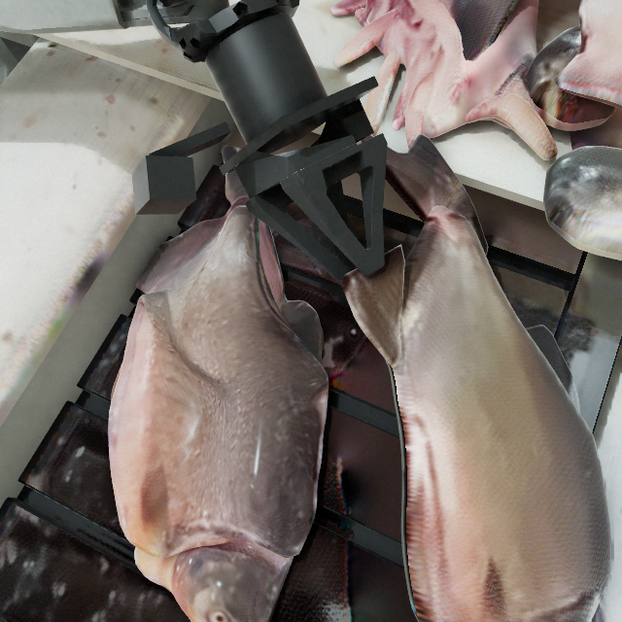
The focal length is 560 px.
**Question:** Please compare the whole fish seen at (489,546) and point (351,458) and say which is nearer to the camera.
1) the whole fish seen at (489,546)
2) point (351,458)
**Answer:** 1) the whole fish seen at (489,546)

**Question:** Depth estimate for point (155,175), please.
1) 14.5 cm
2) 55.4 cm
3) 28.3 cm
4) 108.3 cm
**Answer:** 3) 28.3 cm

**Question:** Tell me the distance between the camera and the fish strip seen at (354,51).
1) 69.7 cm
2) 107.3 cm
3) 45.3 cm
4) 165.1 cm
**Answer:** 3) 45.3 cm

